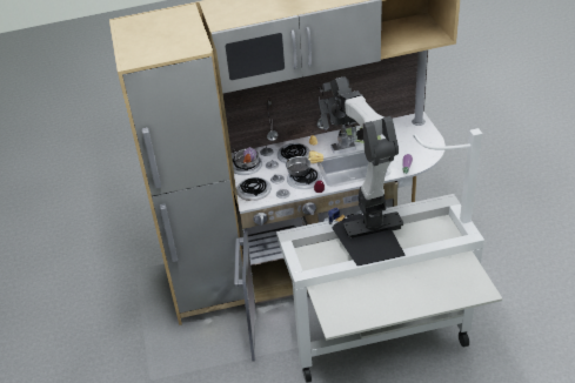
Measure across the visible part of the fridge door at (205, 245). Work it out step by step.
True size ≈ 27.6 cm
Edges: (165, 254), (236, 239)
Apparent size = √((236 − 165)² + (254 − 239)²) = 73 px
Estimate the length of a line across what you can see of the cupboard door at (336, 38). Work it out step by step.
True size ≈ 28.4 cm
Edges: (299, 46), (380, 29)
Apparent size = √((380 − 299)² + (46 − 29)²) = 83 px
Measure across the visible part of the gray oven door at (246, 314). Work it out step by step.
True size ≈ 49.4 cm
Edges: (238, 238), (252, 361)
Apparent size = √((252 − 238)² + (361 − 238)²) = 124 px
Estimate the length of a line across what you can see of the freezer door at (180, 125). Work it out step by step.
True size ≈ 28.7 cm
Edges: (137, 135), (220, 117)
Apparent size = √((220 − 137)² + (135 − 117)²) = 85 px
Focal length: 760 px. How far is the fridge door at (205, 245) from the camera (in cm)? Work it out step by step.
Depth = focal length × true size / apparent size = 760 × 27.6 / 73 = 287.3 cm
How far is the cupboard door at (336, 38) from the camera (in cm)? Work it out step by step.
Depth = focal length × true size / apparent size = 760 × 28.4 / 83 = 260.0 cm
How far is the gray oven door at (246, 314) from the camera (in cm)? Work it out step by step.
Depth = focal length × true size / apparent size = 760 × 49.4 / 124 = 302.8 cm
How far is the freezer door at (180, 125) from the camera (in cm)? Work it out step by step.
Depth = focal length × true size / apparent size = 760 × 28.7 / 85 = 256.6 cm
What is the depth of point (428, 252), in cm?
255.3
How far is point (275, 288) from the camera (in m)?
3.236
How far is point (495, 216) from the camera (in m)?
3.439
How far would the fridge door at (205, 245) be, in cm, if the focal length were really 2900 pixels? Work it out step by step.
Depth = focal length × true size / apparent size = 2900 × 27.6 / 73 = 1096.4 cm
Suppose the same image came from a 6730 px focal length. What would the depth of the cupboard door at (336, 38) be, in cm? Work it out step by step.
Depth = focal length × true size / apparent size = 6730 × 28.4 / 83 = 2302.8 cm
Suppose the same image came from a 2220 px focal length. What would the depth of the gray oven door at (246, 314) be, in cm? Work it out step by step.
Depth = focal length × true size / apparent size = 2220 × 49.4 / 124 = 884.4 cm
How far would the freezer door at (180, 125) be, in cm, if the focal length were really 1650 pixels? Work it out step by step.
Depth = focal length × true size / apparent size = 1650 × 28.7 / 85 = 557.1 cm
